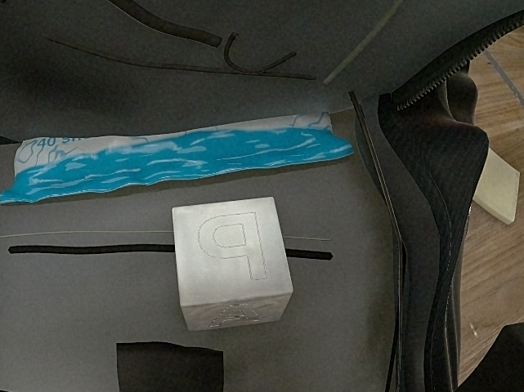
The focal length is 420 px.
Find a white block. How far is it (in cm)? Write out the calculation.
Position in the image: (227, 275)
Endpoints: (176, 269), (286, 258)
Size in pixels = √((286 − 176)² + (269 − 258)²) = 111 px
Actual size ≈ 5.2 cm
Depth = focal length × actual size ÷ size in pixels = 420 × 5.2 ÷ 111 = 19.7 cm
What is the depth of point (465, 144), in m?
0.194
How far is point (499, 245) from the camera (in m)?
0.365
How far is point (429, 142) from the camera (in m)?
0.204
